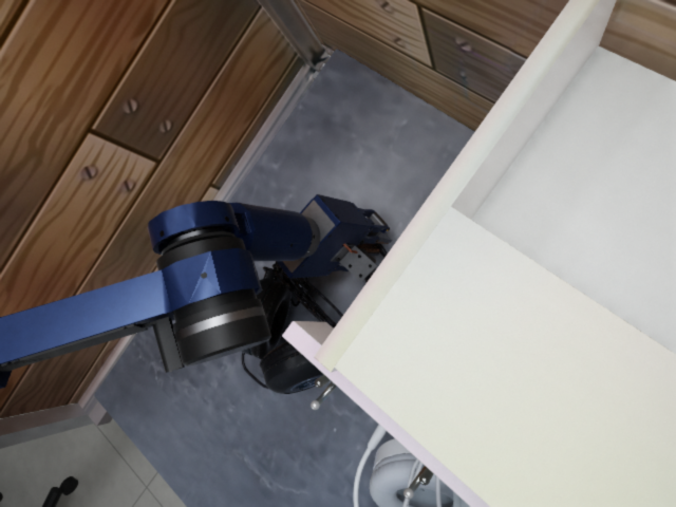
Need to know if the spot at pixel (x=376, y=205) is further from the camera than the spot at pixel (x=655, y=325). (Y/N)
Y
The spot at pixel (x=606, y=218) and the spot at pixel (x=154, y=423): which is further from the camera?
spot at pixel (x=154, y=423)
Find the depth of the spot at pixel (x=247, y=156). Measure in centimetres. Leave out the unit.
82.4
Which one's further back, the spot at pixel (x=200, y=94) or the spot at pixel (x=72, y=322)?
spot at pixel (x=200, y=94)
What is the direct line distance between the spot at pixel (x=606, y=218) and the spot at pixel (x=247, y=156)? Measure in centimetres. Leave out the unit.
63.9
